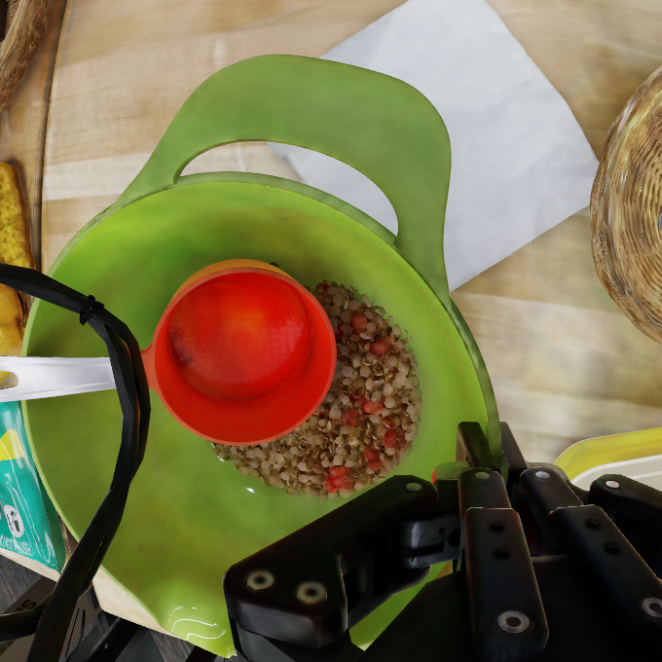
[request] Does the wicker basket @ column 20, row 49 appear deeper in the image than the green bowl @ column 294, row 227? (Y/N)
[reply] Y
[request] Find the real distance, not the image one, between the green bowl @ column 294, row 227 and the wicker basket @ column 20, row 49. Report lengths in centimeters. Round it.
[reply] 29 cm
[request] the spot at pixel column 85, row 578 further from lens than the spot at pixel column 358, row 379
(Y/N)
[reply] N
[request] What distance separates the spot at pixel column 224, row 605 from the camera in centimeters? Round it.
[reply] 20 cm
[request] From the camera's point of view, which is nearer: the spot at pixel column 459, row 571 or the spot at pixel column 43, row 346?
[reply] the spot at pixel column 459, row 571
[request] How far is the spot at pixel column 477, row 581 located from the spot at pixel column 358, row 379 in centimeters? Round it.
[reply] 14 cm
[request] When you look at this photo, can you tell me which of the two, the spot at pixel column 477, row 581 or the spot at pixel column 482, row 5, is positioned farther away from the camera that took it?
[reply] the spot at pixel column 482, row 5
